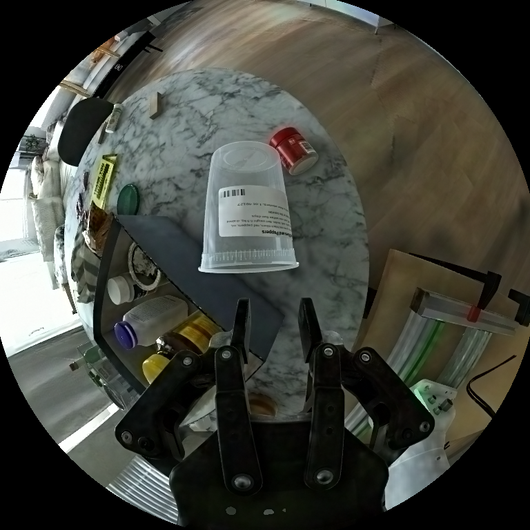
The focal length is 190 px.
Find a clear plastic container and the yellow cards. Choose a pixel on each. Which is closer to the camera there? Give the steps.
Clear plastic container: pixel (237, 221), depth ≈ 16.7 cm
Yellow cards: pixel (108, 163), depth ≈ 33.0 cm
Compare the depths: 16.7 < 33.0
Answer: clear plastic container
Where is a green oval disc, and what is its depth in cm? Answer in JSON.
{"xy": [128, 199], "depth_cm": 31.6}
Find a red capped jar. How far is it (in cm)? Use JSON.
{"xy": [291, 156], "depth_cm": 19.7}
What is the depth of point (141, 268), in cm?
27.6
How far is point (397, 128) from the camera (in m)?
0.71
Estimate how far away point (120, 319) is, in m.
0.35
